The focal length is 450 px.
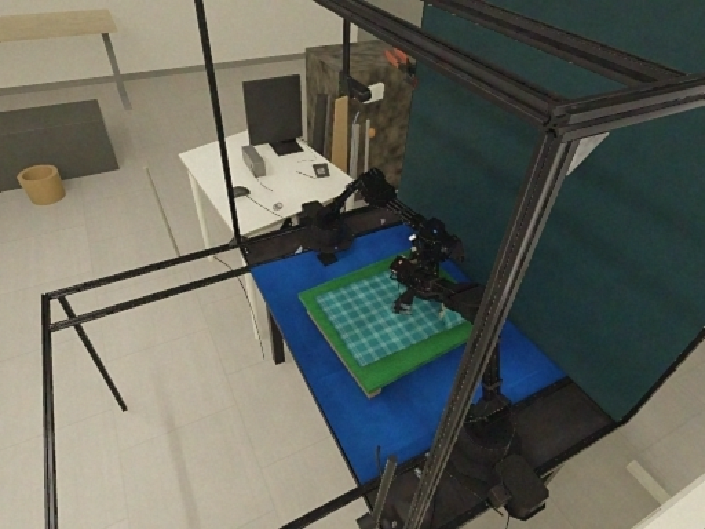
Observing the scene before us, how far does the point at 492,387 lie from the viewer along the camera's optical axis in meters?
1.027

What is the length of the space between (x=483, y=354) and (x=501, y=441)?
72.8cm

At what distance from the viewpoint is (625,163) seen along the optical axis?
3.376 feet

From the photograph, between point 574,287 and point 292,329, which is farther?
point 292,329

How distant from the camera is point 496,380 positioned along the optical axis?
3.435 feet

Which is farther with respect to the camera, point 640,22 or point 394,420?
point 394,420

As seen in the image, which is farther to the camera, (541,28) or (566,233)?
(566,233)

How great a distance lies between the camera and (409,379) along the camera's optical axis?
1327mm

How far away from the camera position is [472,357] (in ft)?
1.548

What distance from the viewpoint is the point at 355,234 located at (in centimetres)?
180.3

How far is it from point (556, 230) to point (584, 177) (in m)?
0.179

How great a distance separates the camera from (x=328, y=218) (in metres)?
1.682

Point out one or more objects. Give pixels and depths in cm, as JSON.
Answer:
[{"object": "monitor", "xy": [282, 115], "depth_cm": 227.9}, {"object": "board", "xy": [371, 374], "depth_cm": 123.4}]

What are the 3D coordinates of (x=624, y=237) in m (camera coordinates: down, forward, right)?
(-0.065, 1.082, 0.659)

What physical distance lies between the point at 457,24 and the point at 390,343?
3.274 ft

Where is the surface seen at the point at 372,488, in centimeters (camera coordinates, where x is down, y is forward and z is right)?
(53.8, 107.5, 4.8)

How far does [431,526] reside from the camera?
1.036m

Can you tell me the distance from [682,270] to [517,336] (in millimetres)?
564
